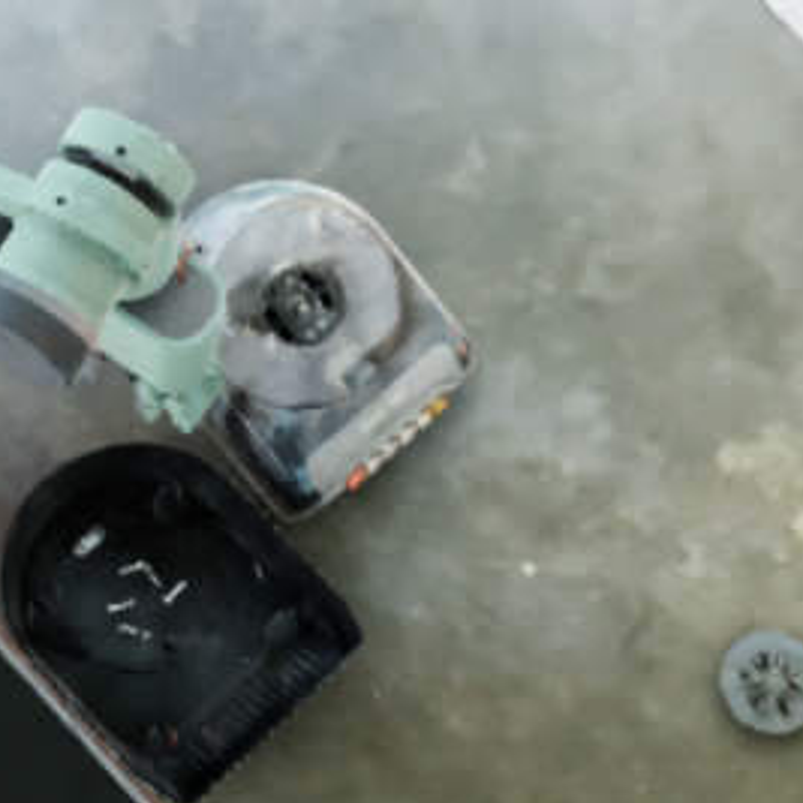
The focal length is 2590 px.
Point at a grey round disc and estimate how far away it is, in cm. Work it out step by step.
Location: (765, 672)
Edge pixels: (772, 631), (772, 733)
Size in the image = 733 − 631 = 102 px
Physical size ≈ 5.8 cm
Depth = focal length × physical size / size in the image = 2590 × 5.8 / 102 = 147.3 cm
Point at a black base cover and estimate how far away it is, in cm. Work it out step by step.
Location: (263, 651)
Edge pixels: (43, 478), (277, 727)
Size in the image = √((277 − 43)² + (727 − 478)²) = 342 px
Physical size ≈ 18.7 cm
Depth = focal length × physical size / size in the image = 2590 × 18.7 / 342 = 141.6 cm
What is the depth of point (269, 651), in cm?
145.2
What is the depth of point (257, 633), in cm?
146.1
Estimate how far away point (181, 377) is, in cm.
125.2
